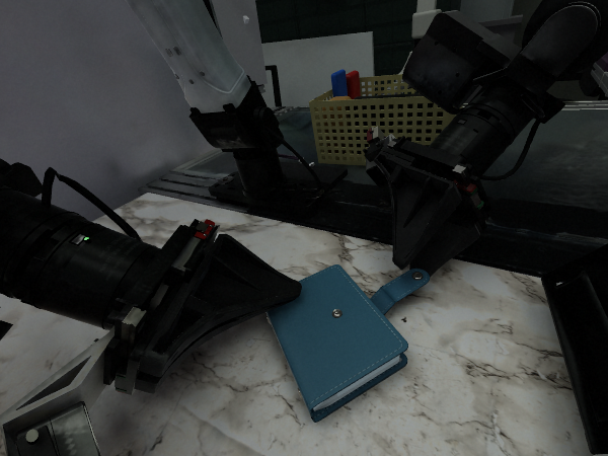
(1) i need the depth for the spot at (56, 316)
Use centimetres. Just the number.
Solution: 32.6
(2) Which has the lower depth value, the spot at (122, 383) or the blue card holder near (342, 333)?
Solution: spot at (122, 383)
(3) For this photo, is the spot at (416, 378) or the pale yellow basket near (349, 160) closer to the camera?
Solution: spot at (416, 378)
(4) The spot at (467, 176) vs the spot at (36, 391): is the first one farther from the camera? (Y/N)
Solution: Y
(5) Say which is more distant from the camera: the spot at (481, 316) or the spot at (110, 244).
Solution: spot at (481, 316)
